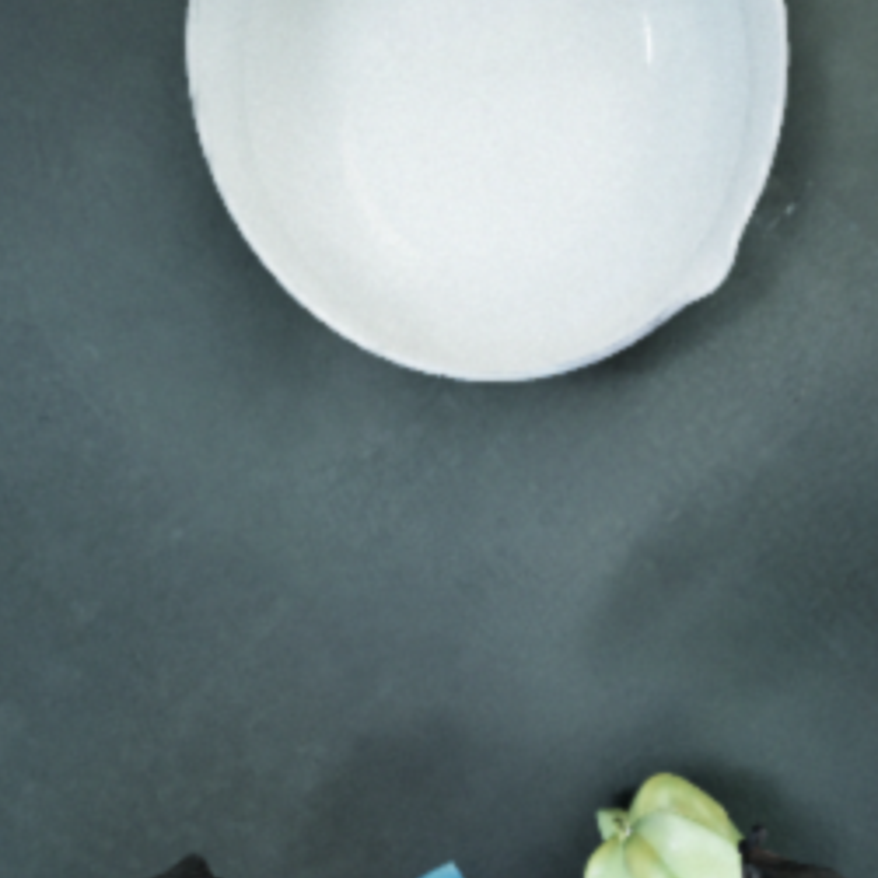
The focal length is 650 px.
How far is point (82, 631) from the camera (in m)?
0.196
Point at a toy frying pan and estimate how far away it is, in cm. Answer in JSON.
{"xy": [554, 173], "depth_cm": 15.8}
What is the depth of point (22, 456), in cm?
18.4
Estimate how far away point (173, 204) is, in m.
0.166
